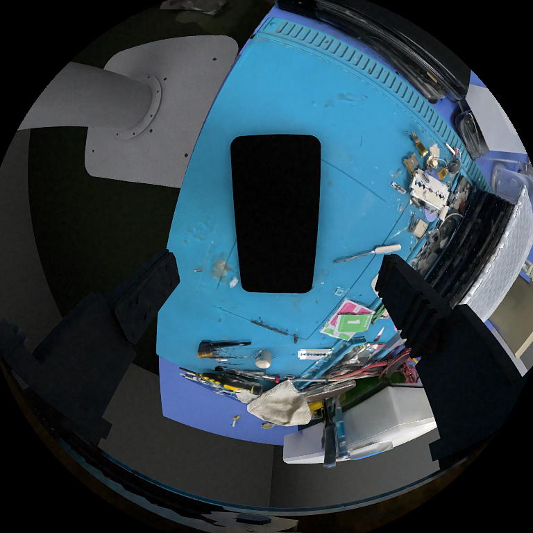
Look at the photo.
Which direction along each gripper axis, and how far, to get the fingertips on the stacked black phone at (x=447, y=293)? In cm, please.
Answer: Measured from the fingertips in the gripper's own frame, the stacked black phone at (x=447, y=293) lies 15.1 cm to the right, 4.2 cm down and 4.1 cm forward.
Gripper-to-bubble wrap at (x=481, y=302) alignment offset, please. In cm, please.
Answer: Roughly 17.9 cm to the right and 3.6 cm down.
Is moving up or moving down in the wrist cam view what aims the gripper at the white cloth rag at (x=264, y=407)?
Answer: Down, as the camera sees it.
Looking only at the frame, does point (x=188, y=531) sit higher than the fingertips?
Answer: No.
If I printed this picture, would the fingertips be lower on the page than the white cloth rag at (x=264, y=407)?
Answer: No.
